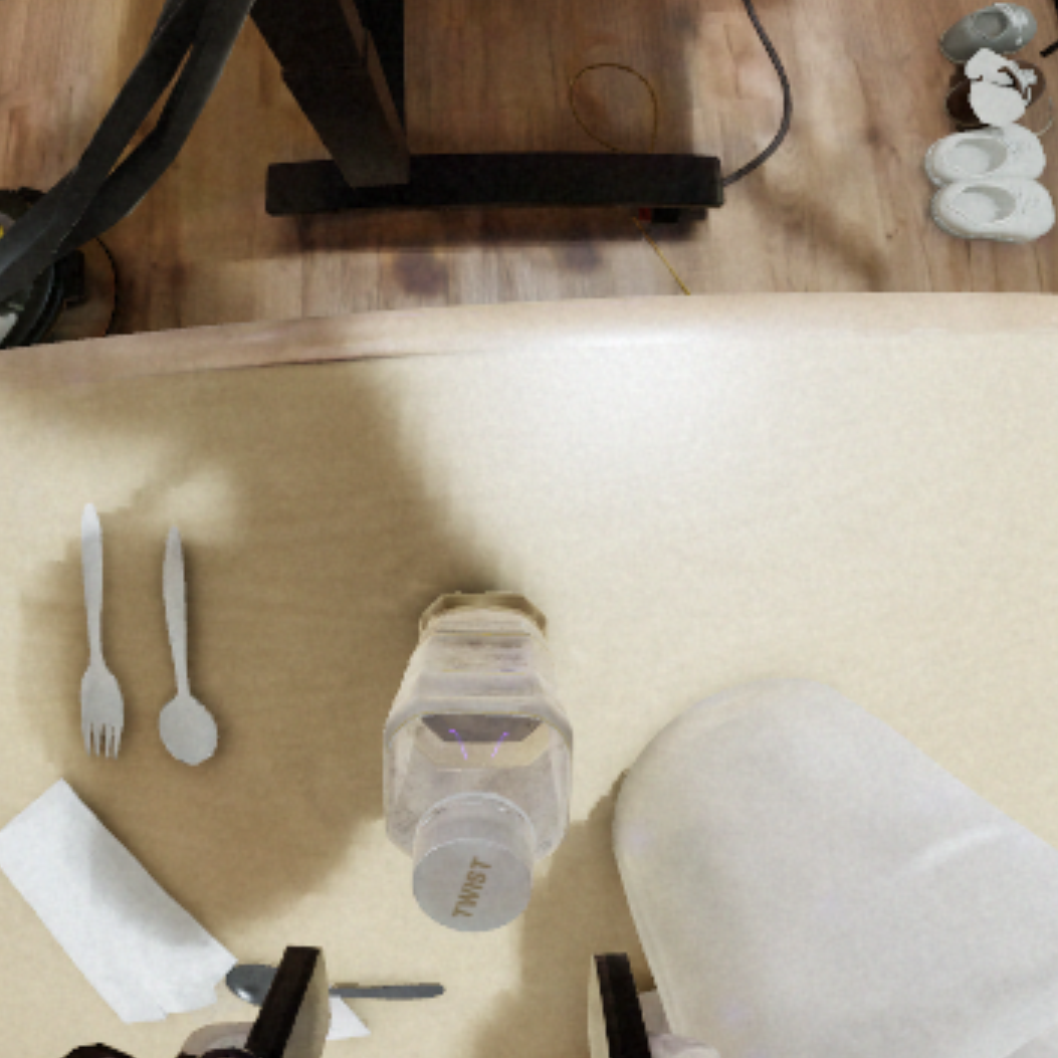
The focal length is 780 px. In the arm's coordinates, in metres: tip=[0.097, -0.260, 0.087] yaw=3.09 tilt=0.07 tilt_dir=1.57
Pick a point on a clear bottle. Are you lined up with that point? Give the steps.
Clear bottle: pixel (456, 706)
Where the gripper would land: (463, 896)
Offset right in the image ≈ -0.004 m
Offset up in the image ≈ 0.031 m
Image right, in the arm's axes = (cos(yaw), sin(yaw)) = (cos(3.09), sin(3.09)) = (-0.999, 0.052)
Image up, in the arm's axes = (-sin(yaw), cos(yaw)) = (-0.052, -0.999)
Move = offset right × image right + offset up × image up = -0.004 × (-0.999, 0.052) + 0.031 × (-0.052, -0.999) = (0.002, -0.031) m
Goal = tip + move = (0.097, -0.260) + (0.002, -0.031) = (0.099, -0.291) m
Distance to move = √(0.002² + (-0.031)²) = 0.031 m
Lined up (within 0.02 m)? 0.031 ≥ 0.02, so no
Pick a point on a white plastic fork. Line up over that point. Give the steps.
White plastic fork: pixel (97, 709)
Where the gripper would land: (463, 896)
Offset right in the image ≈ -0.215 m
Offset up in the image ≈ -0.045 m (measured in the arm's xy plane; from this camera angle, the point appears above the landing spot)
Image right, in the arm's axes = (cos(yaw), sin(yaw)) = (cos(3.09), sin(3.09)) = (-0.999, 0.052)
Image up, in the arm's axes = (-sin(yaw), cos(yaw)) = (-0.052, -0.999)
Move = offset right × image right + offset up × image up = -0.215 × (-0.999, 0.052) + (-0.045) × (-0.052, -0.999) = (0.217, 0.034) m
Goal = tip + move = (0.097, -0.260) + (0.217, 0.034) = (0.314, -0.226) m
Distance to move = √(0.217² + 0.034²) = 0.220 m
Lined up to begin with (within 0.02 m)? 0.220 ≥ 0.02, so no
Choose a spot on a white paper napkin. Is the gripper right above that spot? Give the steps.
White paper napkin: pixel (64, 863)
Where the gripper would land: (463, 896)
Offset right in the image ≈ -0.259 m
Offset up in the image ≈ -0.158 m (measured in the arm's xy plane; from this camera angle, the point appears above the landing spot)
Image right, in the arm's axes = (cos(yaw), sin(yaw)) = (cos(3.09), sin(3.09)) = (-0.999, 0.052)
Image up, in the arm's axes = (-sin(yaw), cos(yaw)) = (-0.052, -0.999)
Move = offset right × image right + offset up × image up = -0.259 × (-0.999, 0.052) + (-0.158) × (-0.052, -0.999) = (0.267, 0.144) m
Goal = tip + move = (0.097, -0.260) + (0.267, 0.144) = (0.364, -0.116) m
Distance to move = √(0.267² + 0.144²) = 0.303 m
Lined up (within 0.02 m)? 0.303 ≥ 0.02, so no
